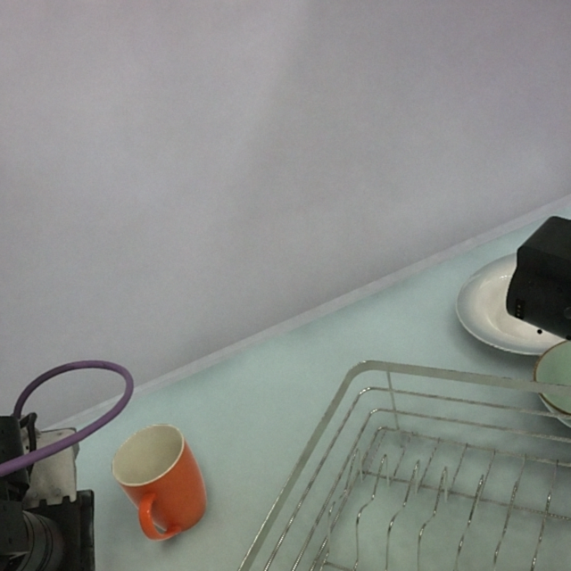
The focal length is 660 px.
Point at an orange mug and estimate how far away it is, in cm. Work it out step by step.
Position in the image: (162, 494)
Edge pixels: (135, 431), (187, 529)
Size in pixels = √((187 - 135)² + (529 - 431)²) = 111 px
True size ≈ 12.2 cm
Depth = focal length · true size / size in pixels = 660 · 12.2 / 111 = 72.5 cm
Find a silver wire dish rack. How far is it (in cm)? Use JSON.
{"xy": [397, 368], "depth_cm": 69.6}
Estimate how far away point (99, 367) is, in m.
0.58
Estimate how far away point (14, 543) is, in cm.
44.0
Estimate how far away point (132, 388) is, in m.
0.52
